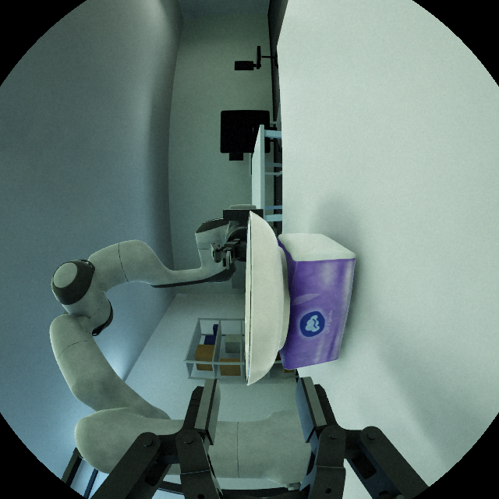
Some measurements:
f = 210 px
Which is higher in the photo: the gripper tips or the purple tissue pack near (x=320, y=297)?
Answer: the purple tissue pack near (x=320, y=297)
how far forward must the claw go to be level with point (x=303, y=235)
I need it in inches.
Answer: 5.5 inches
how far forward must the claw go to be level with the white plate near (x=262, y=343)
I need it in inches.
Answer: 1.3 inches
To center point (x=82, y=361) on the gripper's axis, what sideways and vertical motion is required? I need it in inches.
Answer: left 12.3 inches; down 5.9 inches
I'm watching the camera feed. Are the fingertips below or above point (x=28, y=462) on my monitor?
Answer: above
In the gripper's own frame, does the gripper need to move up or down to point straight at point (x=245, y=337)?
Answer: down
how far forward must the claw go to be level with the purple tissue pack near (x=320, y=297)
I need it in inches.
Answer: 2.6 inches
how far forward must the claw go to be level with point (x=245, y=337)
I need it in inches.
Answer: 6.0 inches
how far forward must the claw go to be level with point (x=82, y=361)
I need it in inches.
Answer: 4.4 inches
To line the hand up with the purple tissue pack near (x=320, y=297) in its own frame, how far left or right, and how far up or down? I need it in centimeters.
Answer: right 5.3 centimeters; up 3.1 centimeters
